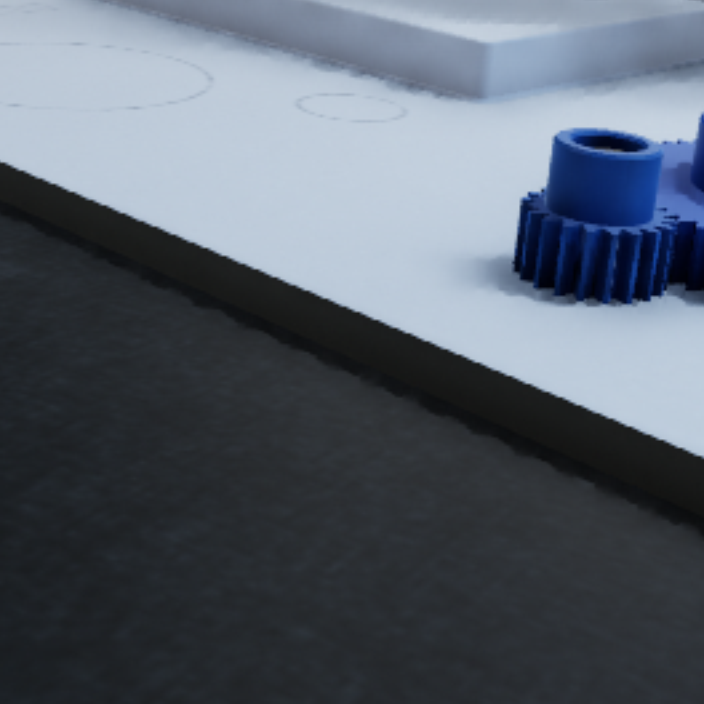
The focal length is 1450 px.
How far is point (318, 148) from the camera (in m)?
0.27
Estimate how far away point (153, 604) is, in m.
0.14
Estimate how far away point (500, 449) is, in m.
0.17
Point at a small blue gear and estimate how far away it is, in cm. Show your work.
Pixel: (606, 206)
Opposite edges: (520, 205), (677, 225)
Size in pixels = sqrt((677 - 520)^2 + (225 - 205)^2) = 158 px
Physical size ≈ 2.2 cm
Depth = focal length * physical size / size in pixels = 1450 * 2.2 / 158 = 20.2 cm
